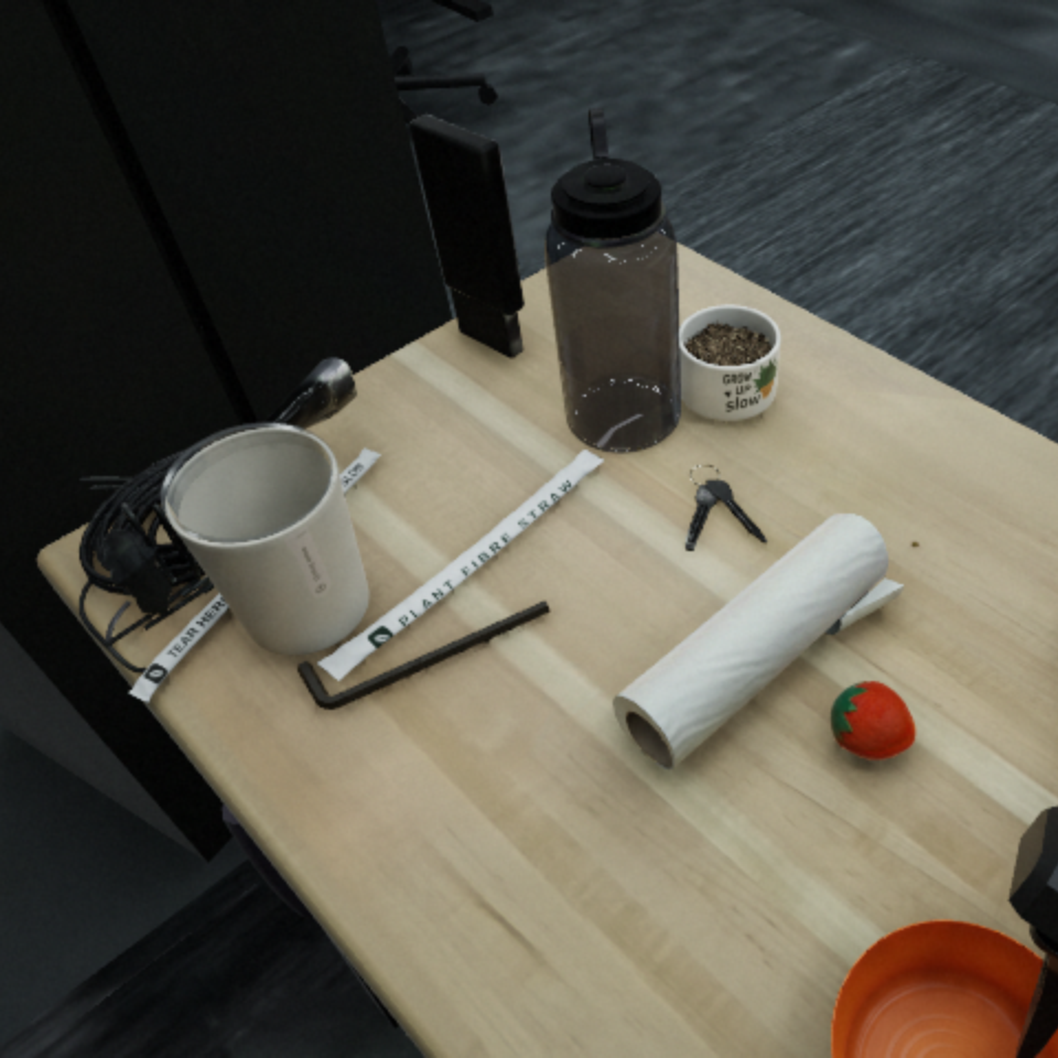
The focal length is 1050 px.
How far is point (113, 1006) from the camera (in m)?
1.481
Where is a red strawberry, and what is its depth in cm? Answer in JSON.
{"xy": [882, 730], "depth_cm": 59.2}
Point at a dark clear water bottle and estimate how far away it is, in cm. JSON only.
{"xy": [591, 285], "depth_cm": 68.3}
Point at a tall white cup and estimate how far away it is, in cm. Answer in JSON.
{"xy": [287, 501], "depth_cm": 68.7}
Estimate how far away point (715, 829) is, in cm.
59.1
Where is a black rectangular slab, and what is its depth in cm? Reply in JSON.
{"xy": [494, 274], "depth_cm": 81.0}
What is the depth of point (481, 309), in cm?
85.6
